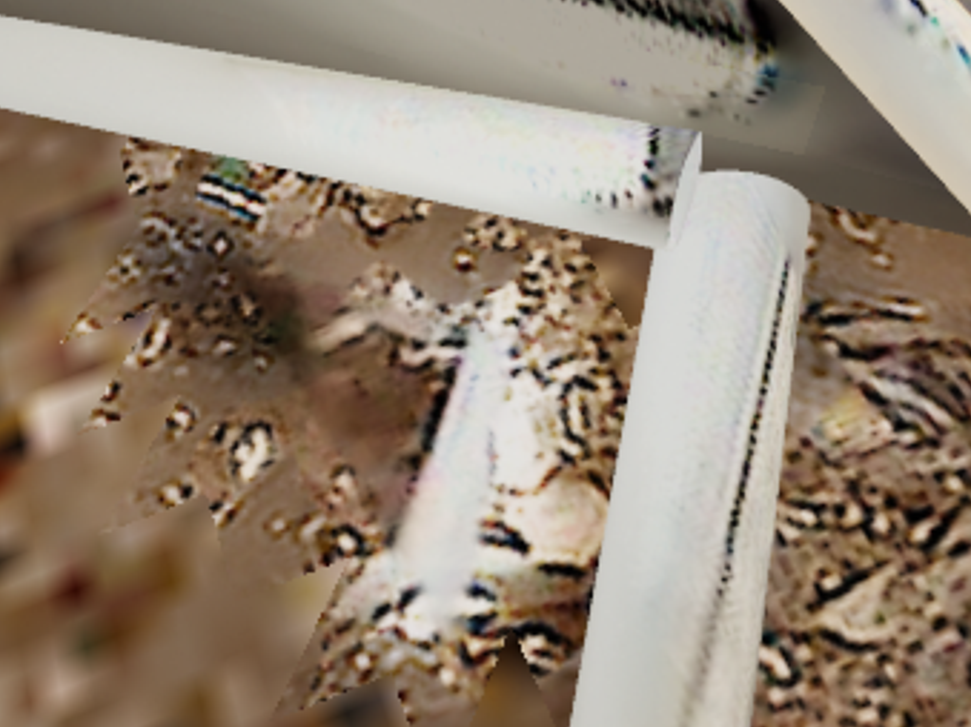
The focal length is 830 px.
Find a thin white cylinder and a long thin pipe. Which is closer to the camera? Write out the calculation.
Thin white cylinder: at (118, 87), depth ≈ 19.2 cm
Long thin pipe: at (952, 95), depth ≈ 13.8 cm
Comparison: 13.8 < 19.2
Closer to the camera: long thin pipe
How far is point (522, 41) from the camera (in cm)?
17.5
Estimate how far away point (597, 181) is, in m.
0.154
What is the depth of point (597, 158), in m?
0.154
